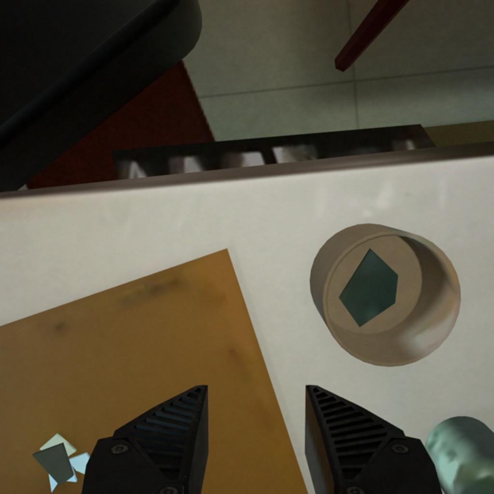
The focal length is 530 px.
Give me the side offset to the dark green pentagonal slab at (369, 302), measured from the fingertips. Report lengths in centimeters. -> right 5.7 cm
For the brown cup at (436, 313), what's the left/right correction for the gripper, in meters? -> right 0.082 m
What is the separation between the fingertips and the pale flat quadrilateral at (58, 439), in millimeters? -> approx. 127 mm
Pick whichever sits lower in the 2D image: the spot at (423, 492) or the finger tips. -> the spot at (423, 492)
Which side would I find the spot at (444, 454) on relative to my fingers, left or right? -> right
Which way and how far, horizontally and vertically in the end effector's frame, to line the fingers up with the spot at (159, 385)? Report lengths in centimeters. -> left 4.8 cm; down 1.3 cm
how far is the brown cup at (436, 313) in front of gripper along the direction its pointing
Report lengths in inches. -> approx. 1.6 in
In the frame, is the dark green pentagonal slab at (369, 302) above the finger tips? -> yes
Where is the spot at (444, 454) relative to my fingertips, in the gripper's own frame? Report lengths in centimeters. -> right 9.1 cm; down 4.0 cm; forward 4.8 cm
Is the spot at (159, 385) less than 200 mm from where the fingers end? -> yes
